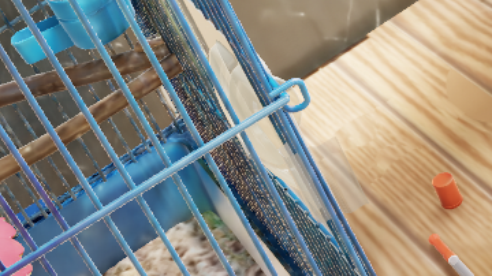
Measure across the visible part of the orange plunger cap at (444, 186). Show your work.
Actual span ≈ 2.8 cm
Edge pixels: (438, 174), (455, 207)
Apparent span = √((455 − 438)² + (207 − 174)²) = 37 px
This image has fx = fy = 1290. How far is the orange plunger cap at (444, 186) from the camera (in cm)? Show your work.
Depth = focal length × actual span ÷ apparent span = 1290 × 2.8 ÷ 37 = 97.6 cm
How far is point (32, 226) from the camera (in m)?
1.06
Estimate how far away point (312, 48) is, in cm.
120.6
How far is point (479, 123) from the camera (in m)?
1.05
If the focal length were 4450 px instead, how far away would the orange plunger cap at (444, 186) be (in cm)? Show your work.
Depth = focal length × actual span ÷ apparent span = 4450 × 2.8 ÷ 37 = 336.8 cm
